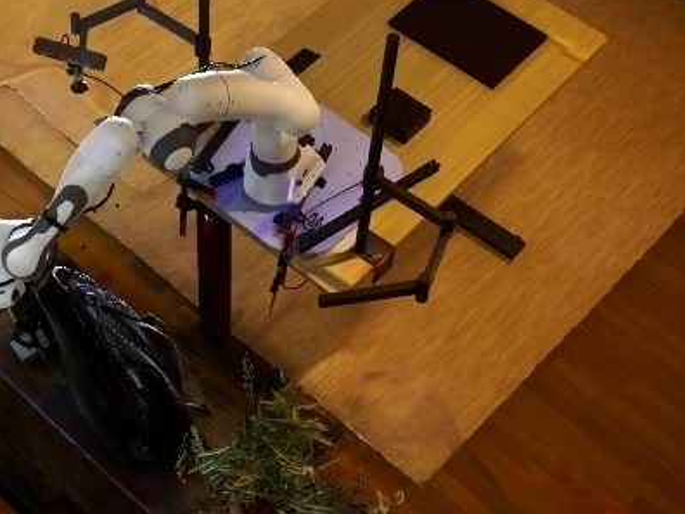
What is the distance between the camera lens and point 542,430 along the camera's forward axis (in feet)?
13.366

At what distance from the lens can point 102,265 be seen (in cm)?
428.2

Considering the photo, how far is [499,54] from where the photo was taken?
3.721 metres

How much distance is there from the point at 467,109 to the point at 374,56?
0.311 meters

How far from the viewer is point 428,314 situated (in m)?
4.280

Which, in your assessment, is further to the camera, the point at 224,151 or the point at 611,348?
the point at 611,348

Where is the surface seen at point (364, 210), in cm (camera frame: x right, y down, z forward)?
(5.1, -11.1, 314.8)

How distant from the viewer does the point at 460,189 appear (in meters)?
4.612

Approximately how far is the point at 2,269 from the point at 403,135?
3.698 ft

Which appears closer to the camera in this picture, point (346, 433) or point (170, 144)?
point (170, 144)

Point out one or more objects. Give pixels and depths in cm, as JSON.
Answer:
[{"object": "thin dark rectangular slab", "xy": [500, 51], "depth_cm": 373.0}, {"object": "black backpack", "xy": [102, 338], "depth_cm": 274.3}, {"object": "green potted palm plant", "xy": [265, 507], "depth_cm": 281.8}]

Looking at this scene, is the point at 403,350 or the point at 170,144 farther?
the point at 403,350

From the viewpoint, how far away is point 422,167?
11.266ft

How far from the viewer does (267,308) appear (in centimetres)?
423.0

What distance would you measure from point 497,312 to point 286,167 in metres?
1.319

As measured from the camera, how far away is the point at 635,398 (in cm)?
417.7

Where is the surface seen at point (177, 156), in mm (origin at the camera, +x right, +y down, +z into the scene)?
(-359, -218, 2859)

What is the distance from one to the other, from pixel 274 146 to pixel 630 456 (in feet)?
5.322
